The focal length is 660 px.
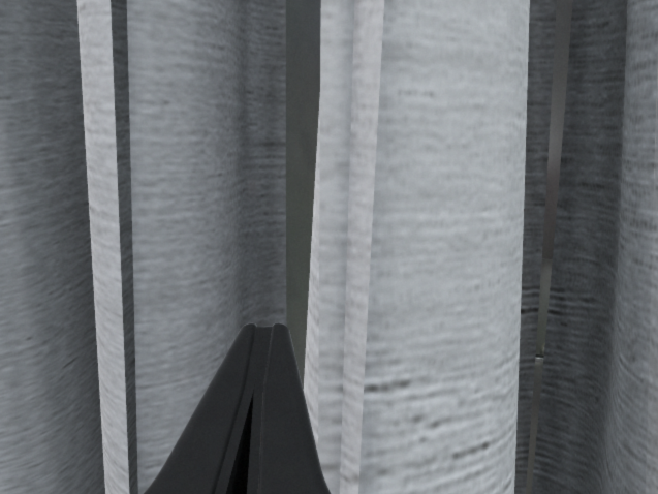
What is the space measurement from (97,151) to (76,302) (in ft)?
0.53

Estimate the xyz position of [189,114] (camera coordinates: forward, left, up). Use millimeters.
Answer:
(210, 44, 42)

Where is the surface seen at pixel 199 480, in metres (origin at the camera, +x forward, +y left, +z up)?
(0.060, 0.012, -0.021)

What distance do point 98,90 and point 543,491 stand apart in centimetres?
23.6

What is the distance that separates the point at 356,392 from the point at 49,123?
234mm

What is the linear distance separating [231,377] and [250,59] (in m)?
0.20

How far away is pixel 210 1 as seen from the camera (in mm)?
212

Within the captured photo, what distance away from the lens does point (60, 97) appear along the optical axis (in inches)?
12.30

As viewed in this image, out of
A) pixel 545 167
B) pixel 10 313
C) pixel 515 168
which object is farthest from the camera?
pixel 10 313

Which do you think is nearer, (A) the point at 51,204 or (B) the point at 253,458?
(B) the point at 253,458

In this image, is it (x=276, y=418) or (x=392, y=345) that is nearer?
(x=276, y=418)

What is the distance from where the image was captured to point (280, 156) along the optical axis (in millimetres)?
274

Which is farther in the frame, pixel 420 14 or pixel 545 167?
pixel 545 167

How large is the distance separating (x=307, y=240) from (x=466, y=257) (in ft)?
6.00

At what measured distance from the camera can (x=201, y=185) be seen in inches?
8.60

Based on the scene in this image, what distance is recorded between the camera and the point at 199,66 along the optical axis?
21.1 cm

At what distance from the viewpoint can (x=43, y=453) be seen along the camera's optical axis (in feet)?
1.05

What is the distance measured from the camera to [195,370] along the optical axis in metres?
0.23

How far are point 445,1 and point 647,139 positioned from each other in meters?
0.07

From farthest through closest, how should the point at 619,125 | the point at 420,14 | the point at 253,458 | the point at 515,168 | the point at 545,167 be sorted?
the point at 545,167 → the point at 619,125 → the point at 515,168 → the point at 420,14 → the point at 253,458

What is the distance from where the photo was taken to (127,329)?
279mm

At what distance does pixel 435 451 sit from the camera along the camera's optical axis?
0.15 meters

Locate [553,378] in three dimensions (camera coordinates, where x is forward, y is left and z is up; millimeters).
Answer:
(273, -93, -54)
